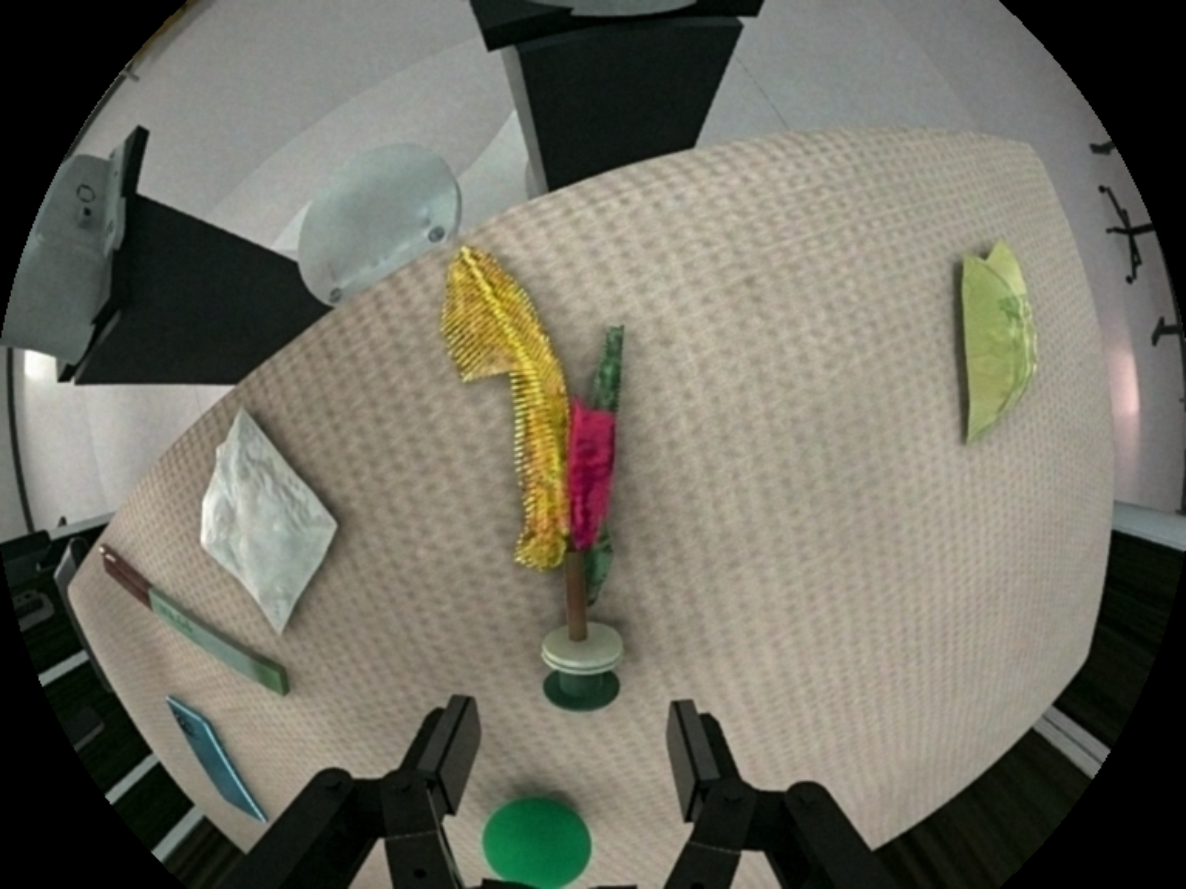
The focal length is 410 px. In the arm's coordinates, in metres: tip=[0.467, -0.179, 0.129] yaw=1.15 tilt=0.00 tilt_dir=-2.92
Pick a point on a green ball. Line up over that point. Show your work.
Green ball: pixel (525, 854)
Where the gripper would land: (575, 670)
Offset right in the image ≈ -0.028 m
Offset up in the image ≈ -0.122 m
Image right, in the arm's axes = (cos(yaw), sin(yaw)) = (cos(1.15), sin(1.15)) = (0.408, 0.913)
Image up, in the arm's axes = (-sin(yaw), cos(yaw)) = (-0.913, 0.408)
Move = offset right · image right + offset up · image up = -0.028 · (0.408, 0.913) + (-0.122) · (-0.913, 0.408) = (0.100, -0.075) m
New position = tip + move = (0.467, -0.179) + (0.100, -0.075) = (0.567, -0.254) m
Length of the move = √(0.100² + (-0.075)²) = 0.125 m
Lined up already (within 0.02 m)? 0.125 ≥ 0.02, so no
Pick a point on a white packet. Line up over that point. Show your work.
White packet: pixel (252, 503)
Where the gripper would land: (575, 670)
Offset right in the image ≈ -0.169 m
Offset up in the image ≈ 0.055 m
Image right, in the arm's axes = (cos(yaw), sin(yaw)) = (cos(1.15), sin(1.15)) = (0.408, 0.913)
Image up, in the arm's axes = (-sin(yaw), cos(yaw)) = (-0.913, 0.408)
Move = offset right · image right + offset up · image up = -0.169 · (0.408, 0.913) + 0.055 · (-0.913, 0.408) = (-0.119, -0.132) m
New position = tip + move = (0.467, -0.179) + (-0.119, -0.132) = (0.348, -0.311) m
Length of the move = √((-0.119)² + (-0.132)²) = 0.178 m
Lined up already (within 0.02 m)? 0.178 ≥ 0.02, so no
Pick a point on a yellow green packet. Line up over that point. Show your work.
Yellow green packet: pixel (989, 349)
Where the gripper would land: (575, 670)
Offset right in the image ≈ 0.219 m
Offset up in the image ≈ 0.138 m
Image right, in the arm's axes = (cos(yaw), sin(yaw)) = (cos(1.15), sin(1.15)) = (0.408, 0.913)
Image up, in the arm's axes = (-sin(yaw), cos(yaw)) = (-0.913, 0.408)
Move = offset right · image right + offset up · image up = 0.219 · (0.408, 0.913) + 0.138 · (-0.913, 0.408) = (-0.037, 0.256) m
New position = tip + move = (0.467, -0.179) + (-0.037, 0.256) = (0.430, 0.077) m
Length of the move = √((-0.037)² + 0.256²) = 0.259 m
Lined up already (within 0.02 m)? 0.259 ≥ 0.02, so no
